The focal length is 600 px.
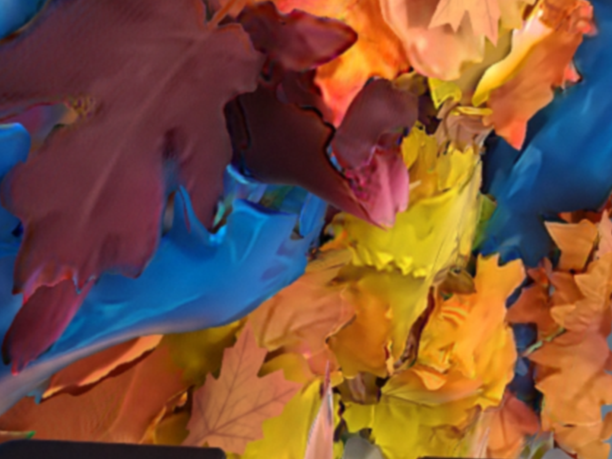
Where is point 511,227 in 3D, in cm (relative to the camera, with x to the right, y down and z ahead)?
(16.1, -0.2, 47.8)

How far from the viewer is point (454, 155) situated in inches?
15.64

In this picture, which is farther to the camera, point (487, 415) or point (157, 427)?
point (487, 415)

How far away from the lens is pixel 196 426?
0.847ft

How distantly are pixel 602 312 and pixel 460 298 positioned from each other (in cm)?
11.9

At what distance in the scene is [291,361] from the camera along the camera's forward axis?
324 mm

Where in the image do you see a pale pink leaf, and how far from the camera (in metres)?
(319, 440), 0.175 metres

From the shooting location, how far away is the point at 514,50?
372 millimetres

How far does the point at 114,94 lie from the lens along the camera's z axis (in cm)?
13.3

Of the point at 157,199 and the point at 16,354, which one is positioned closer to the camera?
the point at 16,354

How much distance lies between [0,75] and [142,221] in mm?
57

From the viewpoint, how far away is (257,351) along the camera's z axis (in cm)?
28.6

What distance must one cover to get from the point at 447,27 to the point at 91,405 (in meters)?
0.210

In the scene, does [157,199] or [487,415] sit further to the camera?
[487,415]

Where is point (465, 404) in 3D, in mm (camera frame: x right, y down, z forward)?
(106, 116, 414)

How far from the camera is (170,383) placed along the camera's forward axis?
0.273 meters

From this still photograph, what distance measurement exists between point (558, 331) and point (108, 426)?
354 mm

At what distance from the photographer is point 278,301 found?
1.041ft
